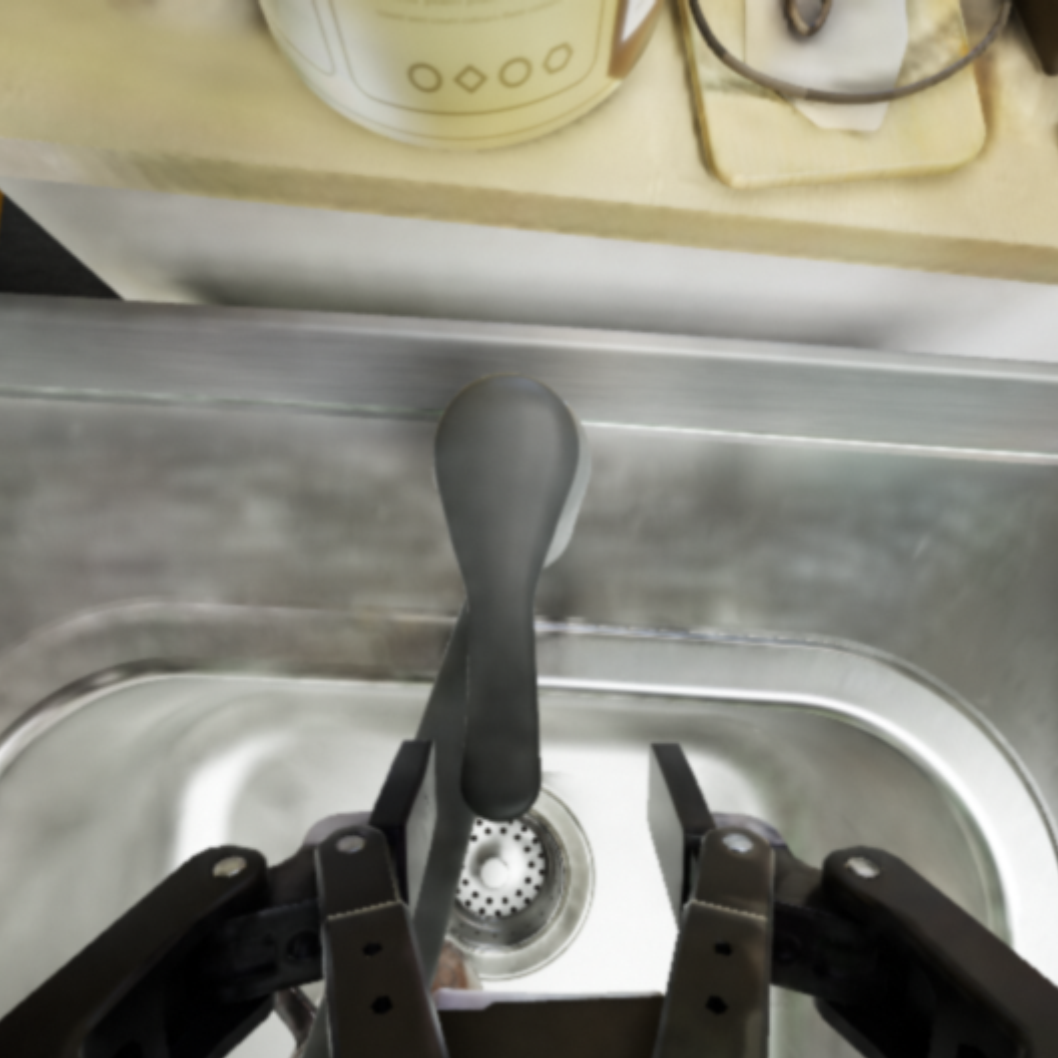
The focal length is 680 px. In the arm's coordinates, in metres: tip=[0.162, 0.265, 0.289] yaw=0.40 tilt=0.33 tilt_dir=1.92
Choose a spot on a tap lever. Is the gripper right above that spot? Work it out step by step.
Tap lever: pixel (489, 519)
Going straight down, the gripper lands at: (529, 704)
Offset right in the image ≈ -0.013 m
Offset up in the image ≈ 0.062 m
Image right, in the arm's axes = (cos(yaw), sin(yaw)) = (cos(0.40), sin(0.40)) = (0.921, 0.389)
Image up, in the arm's axes = (-sin(yaw), cos(yaw)) = (-0.389, 0.921)
Move = offset right × image right + offset up × image up = -0.013 × (0.921, 0.389) + 0.062 × (-0.389, 0.921) = (-0.036, 0.052) m
Target = tip + move = (0.162, 0.265) + (-0.036, 0.052) = (0.126, 0.317) m
Length of the move = √((-0.036)² + 0.052²) = 0.063 m
Lined up (within 0.02 m)? 0.063 ≥ 0.02, so no
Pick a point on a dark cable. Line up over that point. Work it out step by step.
Dark cable: pixel (992, 35)
Going straight down, the gripper lands at: (529, 704)
Offset right in the image ≈ 0.188 m
Offset up in the image ≈ 0.283 m
Image right, in the arm's axes = (cos(yaw), sin(yaw)) = (cos(0.40), sin(0.40)) = (0.921, 0.389)
Image up, in the arm's axes = (-sin(yaw), cos(yaw)) = (-0.389, 0.921)
Move = offset right × image right + offset up × image up = 0.188 × (0.921, 0.389) + 0.283 × (-0.389, 0.921) = (0.063, 0.334) m
Target = tip + move = (0.162, 0.265) + (0.063, 0.334) = (0.225, 0.599) m
Length of the move = √(0.063² + 0.334²) = 0.340 m
Lined up before moving (within 0.02 m)? 0.340 ≥ 0.02, so no
